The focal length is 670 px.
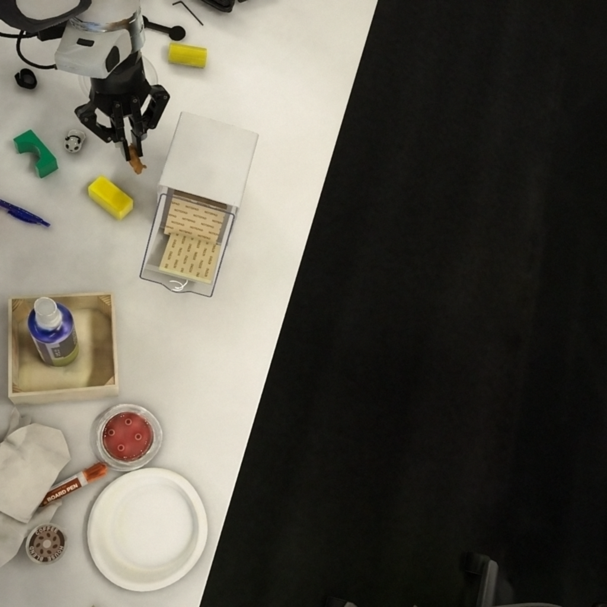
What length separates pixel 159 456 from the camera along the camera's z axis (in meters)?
0.92

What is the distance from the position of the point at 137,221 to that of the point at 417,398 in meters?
1.11

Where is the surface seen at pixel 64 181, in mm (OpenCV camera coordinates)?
(-356, -182, 1006)

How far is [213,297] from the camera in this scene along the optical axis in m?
1.01

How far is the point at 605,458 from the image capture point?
1977 millimetres

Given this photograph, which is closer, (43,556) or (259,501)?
(43,556)

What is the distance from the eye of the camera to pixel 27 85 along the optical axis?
1026mm

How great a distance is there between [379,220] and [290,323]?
0.44m

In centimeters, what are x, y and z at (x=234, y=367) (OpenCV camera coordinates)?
(-10.1, 9.4, 98.4)

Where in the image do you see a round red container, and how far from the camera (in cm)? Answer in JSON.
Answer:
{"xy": [117, 446], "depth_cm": 90.7}

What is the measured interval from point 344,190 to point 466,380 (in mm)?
667

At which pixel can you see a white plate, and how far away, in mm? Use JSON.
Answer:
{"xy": [140, 520], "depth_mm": 885}

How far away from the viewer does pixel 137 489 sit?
0.90 meters

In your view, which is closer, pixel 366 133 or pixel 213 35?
pixel 213 35

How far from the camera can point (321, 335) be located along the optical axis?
1.87m

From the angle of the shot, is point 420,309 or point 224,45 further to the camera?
point 420,309

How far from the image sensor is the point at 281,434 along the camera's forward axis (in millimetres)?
1757

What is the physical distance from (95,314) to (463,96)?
5.607 feet

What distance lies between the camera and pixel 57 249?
97.1cm

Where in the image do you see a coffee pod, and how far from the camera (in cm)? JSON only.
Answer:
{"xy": [39, 541], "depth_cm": 81.3}

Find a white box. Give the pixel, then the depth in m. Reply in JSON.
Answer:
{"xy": [219, 153], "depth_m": 0.928}

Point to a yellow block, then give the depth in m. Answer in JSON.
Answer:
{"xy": [120, 202], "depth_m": 0.987}
